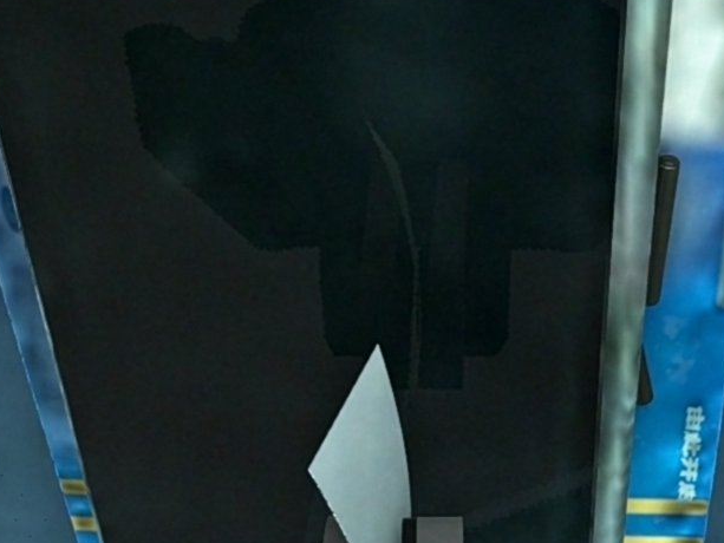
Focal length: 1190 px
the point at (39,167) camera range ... 0.138 metres
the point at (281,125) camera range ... 0.133 metres
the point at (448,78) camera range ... 0.128 metres
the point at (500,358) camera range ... 0.148 metres
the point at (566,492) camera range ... 0.160 metres
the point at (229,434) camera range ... 0.158 metres
